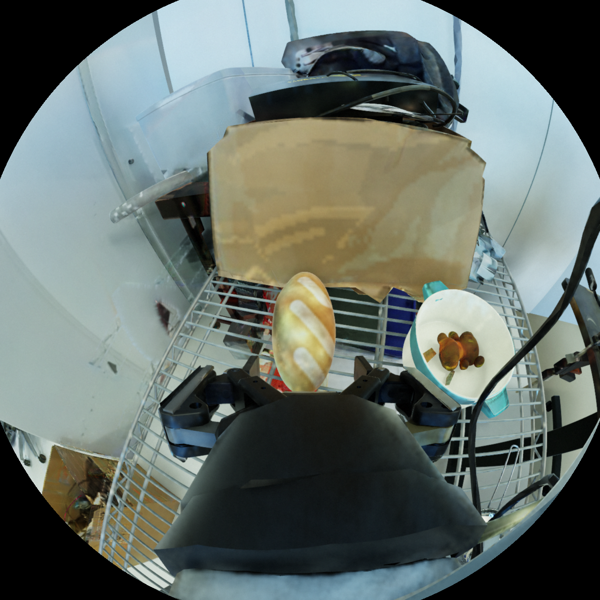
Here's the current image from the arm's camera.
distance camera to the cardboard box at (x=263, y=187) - 10.1 inches
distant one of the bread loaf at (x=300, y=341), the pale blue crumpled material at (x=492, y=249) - The pale blue crumpled material
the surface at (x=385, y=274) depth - 10.7 inches
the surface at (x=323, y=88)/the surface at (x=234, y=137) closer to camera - The surface at (x=323, y=88)
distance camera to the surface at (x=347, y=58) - 11.1 inches
